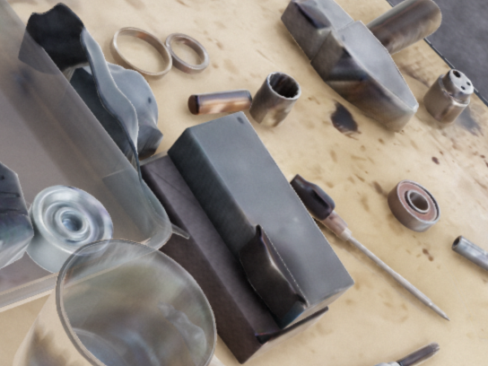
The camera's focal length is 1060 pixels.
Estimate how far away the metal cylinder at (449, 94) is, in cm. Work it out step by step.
Real size ≈ 4.4 cm
Edges: (431, 116), (465, 76)
Size in the image = sqrt((465 - 431)^2 + (116 - 76)^2) = 52 px
Distance from the camera = focal length * real size / size in the image = 1060 * 4.4 / 52 = 89.7 cm
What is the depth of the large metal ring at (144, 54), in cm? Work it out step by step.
Real size ≈ 4.6 cm
Edges: (112, 36), (170, 69)
Size in the image = sqrt((170 - 112)^2 + (69 - 36)^2) = 67 px
Distance from the camera = focal length * real size / size in the image = 1060 * 4.6 / 67 = 72.8 cm
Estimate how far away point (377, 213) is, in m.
0.76
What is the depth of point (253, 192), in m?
0.62
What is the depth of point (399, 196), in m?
0.77
